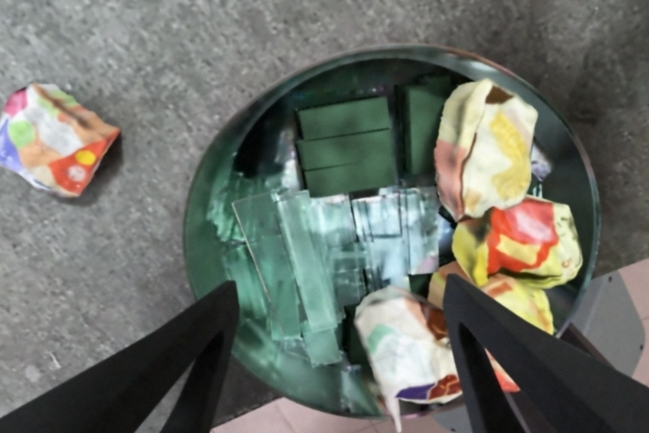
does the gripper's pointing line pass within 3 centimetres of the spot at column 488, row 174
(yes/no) No.
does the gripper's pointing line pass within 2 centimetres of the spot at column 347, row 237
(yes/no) No.
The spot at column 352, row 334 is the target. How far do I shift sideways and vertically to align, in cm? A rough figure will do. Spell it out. Right one centimetre / down eleven centimetres.
